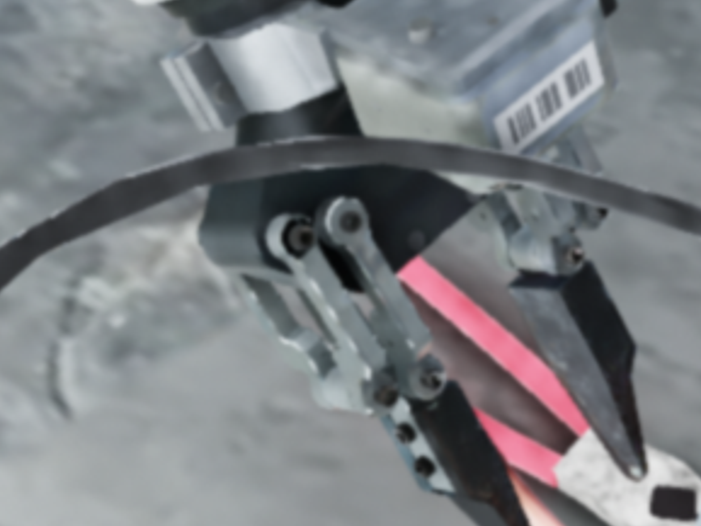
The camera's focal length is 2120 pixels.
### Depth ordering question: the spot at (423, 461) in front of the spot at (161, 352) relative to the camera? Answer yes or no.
Yes

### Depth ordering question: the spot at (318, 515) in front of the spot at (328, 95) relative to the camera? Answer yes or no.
No

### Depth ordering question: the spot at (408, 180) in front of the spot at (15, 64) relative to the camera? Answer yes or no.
Yes

